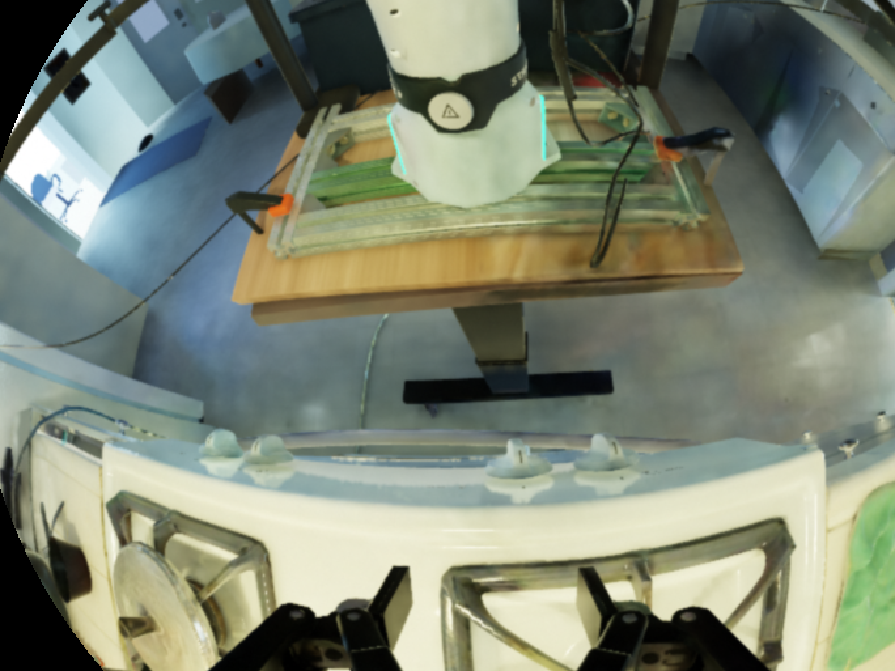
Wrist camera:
Is the separation between the silver pot lid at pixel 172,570 and the tool tip below 20 cm? (Y/N)
N

whats the distance gripper tips -> the burner grate at pixel 458,657
Answer in a sentence.
The distance separating the burner grate at pixel 458,657 from the fingertips is 12.3 cm.

How far sideways must you move the gripper to be aligned with the point at 514,3? Answer in a sentence.
The off-center distance of the point at 514,3 from the gripper centerline is 1.3 cm to the right.

Need to align with the stove knob at pixel 517,455: what's my horizontal and vertical correction? Answer in a sentence.
You point straight at the stove knob at pixel 517,455 after moving 1.6 cm to the right and 2.8 cm up.

